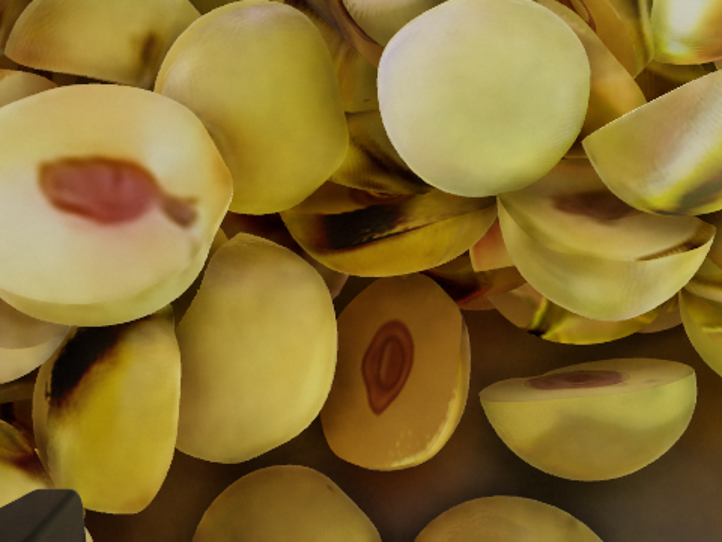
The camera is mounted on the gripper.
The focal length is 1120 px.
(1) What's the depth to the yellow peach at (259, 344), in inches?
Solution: 12.6in
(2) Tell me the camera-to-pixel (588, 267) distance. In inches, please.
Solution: 12.1in
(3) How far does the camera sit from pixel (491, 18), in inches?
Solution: 12.2in
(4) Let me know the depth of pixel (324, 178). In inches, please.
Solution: 13.6in
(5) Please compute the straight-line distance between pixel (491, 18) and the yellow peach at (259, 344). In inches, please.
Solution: 4.4in
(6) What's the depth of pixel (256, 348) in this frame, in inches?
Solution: 12.6in
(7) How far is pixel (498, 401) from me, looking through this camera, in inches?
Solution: 13.1in
